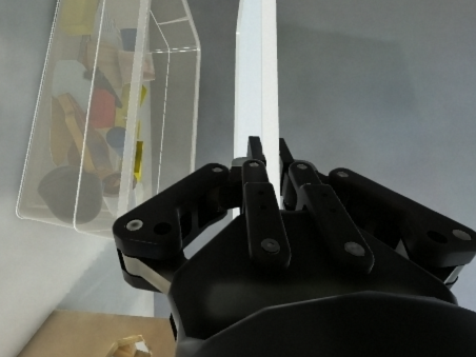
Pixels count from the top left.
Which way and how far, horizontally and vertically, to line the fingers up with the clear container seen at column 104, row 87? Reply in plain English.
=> Aligning the claw with the clear container seen at column 104, row 87 in the gripper's own frame takes 5.3 inches left and 1.0 inches up.
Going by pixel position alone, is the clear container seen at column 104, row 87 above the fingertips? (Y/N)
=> Y.
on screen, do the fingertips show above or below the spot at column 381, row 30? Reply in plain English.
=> The fingertips appear below the spot at column 381, row 30 in the picture.
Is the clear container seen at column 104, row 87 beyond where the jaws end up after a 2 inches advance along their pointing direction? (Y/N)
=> Y
